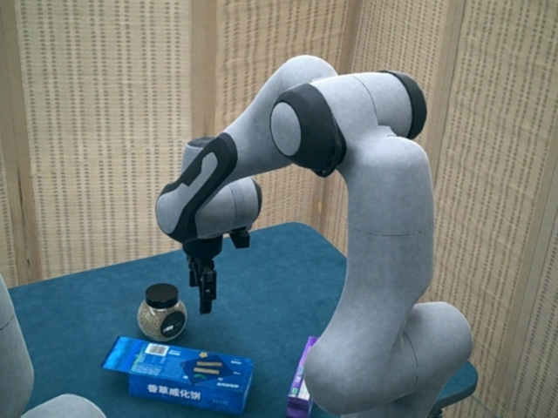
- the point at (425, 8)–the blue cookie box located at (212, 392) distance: 4 ft
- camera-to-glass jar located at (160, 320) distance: 5 ft
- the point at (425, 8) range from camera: 7 ft
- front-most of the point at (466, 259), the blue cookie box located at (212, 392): The blue cookie box located at (212, 392)
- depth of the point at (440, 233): 7 ft
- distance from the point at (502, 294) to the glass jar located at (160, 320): 3 ft
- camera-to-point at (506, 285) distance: 7 ft
